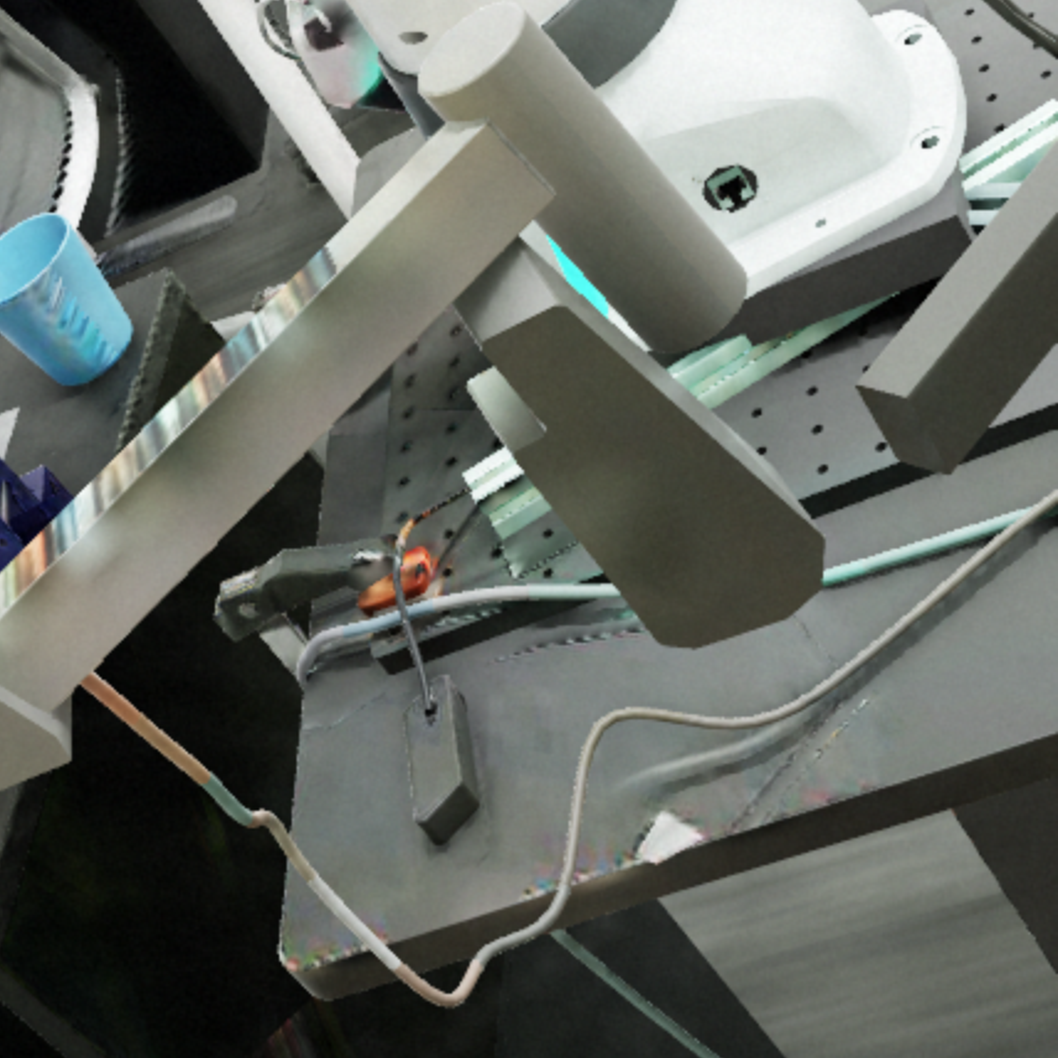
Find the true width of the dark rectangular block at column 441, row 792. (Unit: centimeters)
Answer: 2.8
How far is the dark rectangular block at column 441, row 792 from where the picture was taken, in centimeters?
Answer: 95.9
